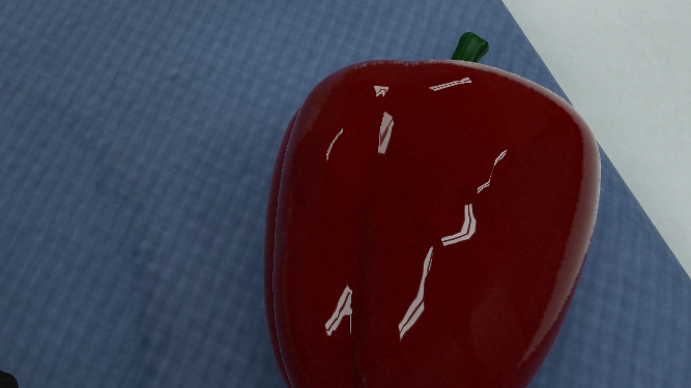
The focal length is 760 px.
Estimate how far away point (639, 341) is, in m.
0.21
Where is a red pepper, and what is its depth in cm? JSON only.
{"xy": [377, 267], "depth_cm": 15.4}
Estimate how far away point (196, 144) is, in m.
0.25
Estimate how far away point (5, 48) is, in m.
0.27
